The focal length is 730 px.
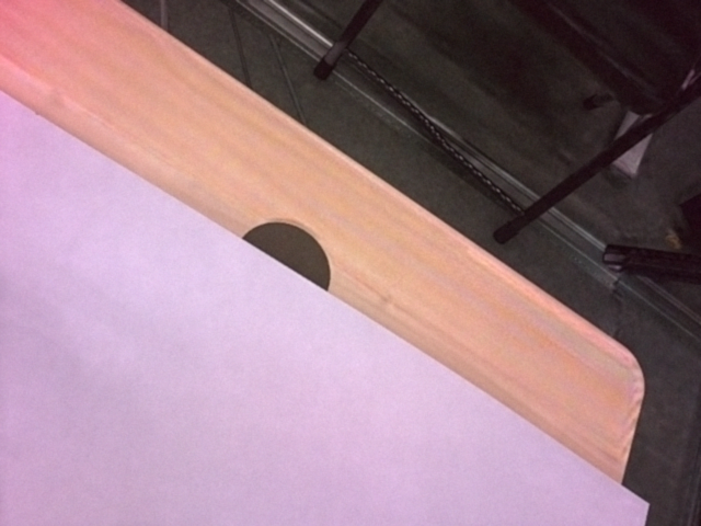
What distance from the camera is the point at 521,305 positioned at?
463mm

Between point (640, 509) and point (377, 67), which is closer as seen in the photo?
point (640, 509)

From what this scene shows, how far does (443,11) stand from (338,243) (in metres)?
1.12

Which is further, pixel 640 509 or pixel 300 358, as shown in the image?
pixel 640 509

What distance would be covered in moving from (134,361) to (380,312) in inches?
5.79

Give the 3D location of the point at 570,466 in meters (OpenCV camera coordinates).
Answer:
(0.122, 0.113, 0.404)

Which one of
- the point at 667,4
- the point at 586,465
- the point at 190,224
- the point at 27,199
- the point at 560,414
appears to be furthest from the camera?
the point at 667,4

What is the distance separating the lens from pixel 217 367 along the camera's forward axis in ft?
1.14

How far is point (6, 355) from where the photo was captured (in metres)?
0.31

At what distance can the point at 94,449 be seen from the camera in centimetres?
31.3

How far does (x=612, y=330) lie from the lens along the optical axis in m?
1.30

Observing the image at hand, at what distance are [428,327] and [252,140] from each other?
0.497 ft

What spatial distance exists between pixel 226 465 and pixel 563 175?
1180 mm

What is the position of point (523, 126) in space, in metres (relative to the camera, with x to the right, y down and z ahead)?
(0.331, -0.261, 1.391)

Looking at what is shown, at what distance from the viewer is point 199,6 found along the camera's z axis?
1197 millimetres

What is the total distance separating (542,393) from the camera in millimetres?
445

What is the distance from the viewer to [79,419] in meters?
0.32
